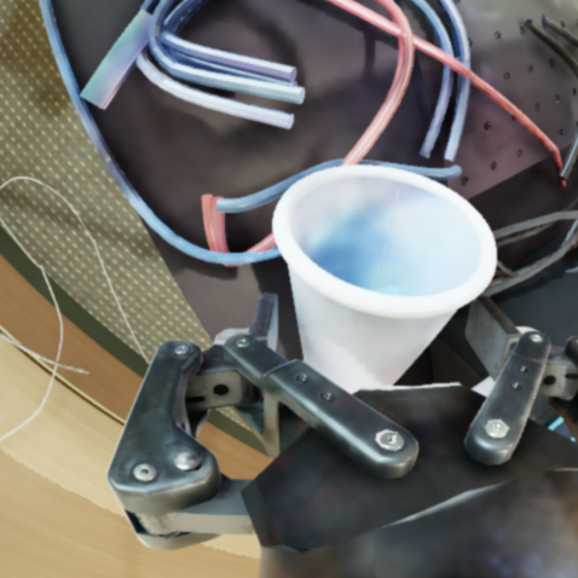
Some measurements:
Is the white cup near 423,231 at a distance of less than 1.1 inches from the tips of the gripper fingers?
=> No
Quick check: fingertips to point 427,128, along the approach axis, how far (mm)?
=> 48 millimeters
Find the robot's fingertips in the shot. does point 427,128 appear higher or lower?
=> Higher
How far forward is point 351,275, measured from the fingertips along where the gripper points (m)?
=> 0.030 meters
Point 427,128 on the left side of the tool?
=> No
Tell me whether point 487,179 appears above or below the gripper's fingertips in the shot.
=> Above
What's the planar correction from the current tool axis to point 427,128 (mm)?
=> Right by 36 millimeters, up by 80 millimeters
